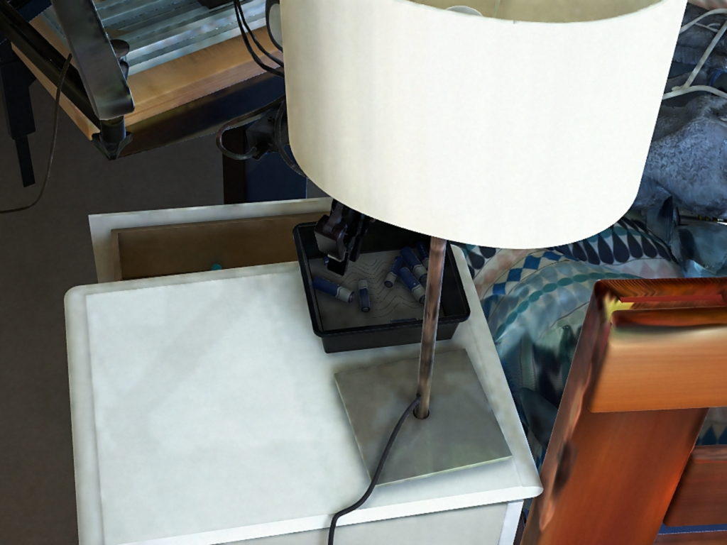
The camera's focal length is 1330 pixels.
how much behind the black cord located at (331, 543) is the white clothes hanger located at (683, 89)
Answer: By about 0.45 m.
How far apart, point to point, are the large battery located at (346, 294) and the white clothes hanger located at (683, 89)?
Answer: About 0.60 m apart.
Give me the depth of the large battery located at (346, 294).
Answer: The large battery located at (346, 294) sits about 1.49 m away.
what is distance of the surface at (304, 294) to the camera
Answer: Looks like 1.51 m.
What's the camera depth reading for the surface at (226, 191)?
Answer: Its depth is about 2.01 m.
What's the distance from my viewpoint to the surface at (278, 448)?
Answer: It's roughly 1.36 m from the lens.
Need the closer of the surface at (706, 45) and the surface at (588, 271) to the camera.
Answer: Going with the surface at (588, 271).
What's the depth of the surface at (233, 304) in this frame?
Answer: It's roughly 1.49 m from the lens.
